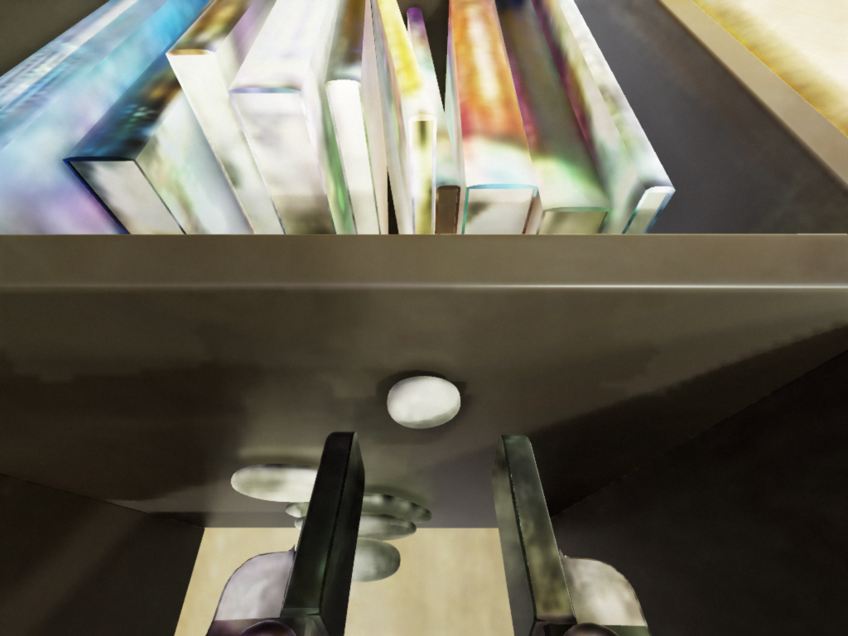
How far are the pincers' tips from the small white pebble at [435, 397]? -> 0.5 inches
how far is the hand from the smooth oval pebble at [301, 476] at the finger tips -> 4.1 inches
Do you know how far the fingertips are from pixel [390, 551]? -> 6.3 inches
What's the horizontal offset of pixel [208, 504] from the tool tip in this view? -> left 6.3 inches
What is the distance that the fingertips are from pixel [611, 107]? -> 6.3 inches
depth from camera for pixel [208, 504] -> 11.2 inches
